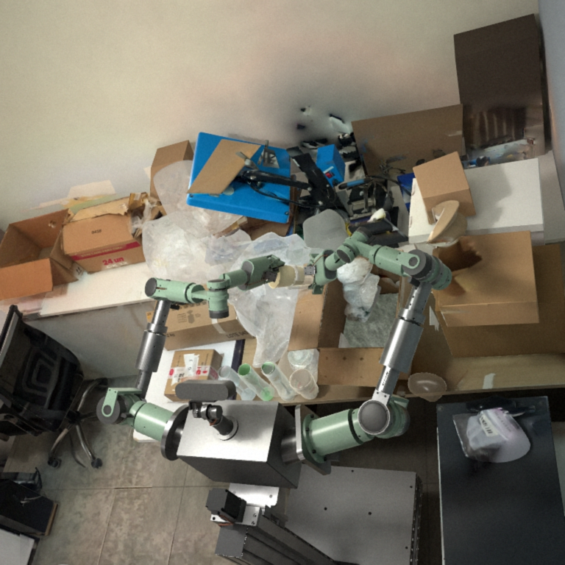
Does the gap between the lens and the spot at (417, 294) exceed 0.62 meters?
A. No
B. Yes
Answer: B.
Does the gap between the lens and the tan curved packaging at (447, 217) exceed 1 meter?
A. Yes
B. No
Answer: A.
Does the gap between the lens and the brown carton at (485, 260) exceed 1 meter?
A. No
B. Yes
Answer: B.
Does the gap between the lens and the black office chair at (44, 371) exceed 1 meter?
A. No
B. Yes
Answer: B.
